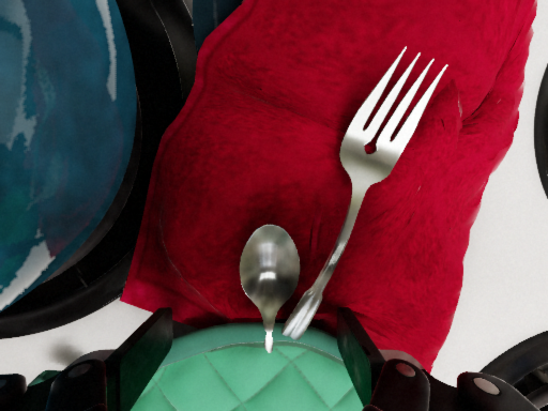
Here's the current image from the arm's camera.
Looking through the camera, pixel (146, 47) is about 12.3 cm away.
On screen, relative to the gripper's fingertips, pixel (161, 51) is higher.
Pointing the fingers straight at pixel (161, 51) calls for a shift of 5.7 cm left and 15.1 cm up.
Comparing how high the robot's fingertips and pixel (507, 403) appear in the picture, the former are higher.
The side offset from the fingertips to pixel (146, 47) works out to 6.6 cm left.
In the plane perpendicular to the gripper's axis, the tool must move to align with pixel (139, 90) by 7.4 cm left and 13.2 cm up.
